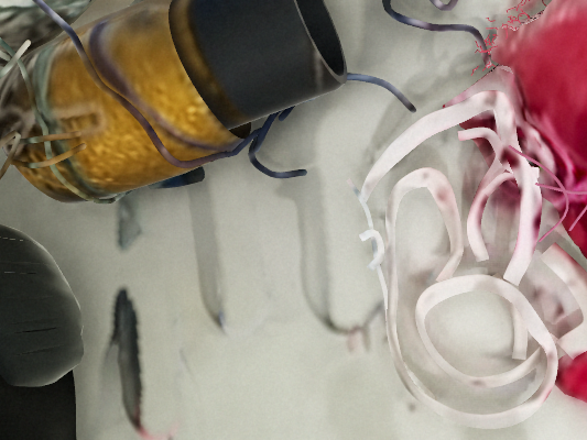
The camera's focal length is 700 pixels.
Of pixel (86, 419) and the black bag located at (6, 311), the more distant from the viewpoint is pixel (86, 419).
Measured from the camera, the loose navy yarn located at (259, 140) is 24 cm away.
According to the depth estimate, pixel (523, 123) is 20 cm from the camera.
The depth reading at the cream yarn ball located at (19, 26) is 23 cm.
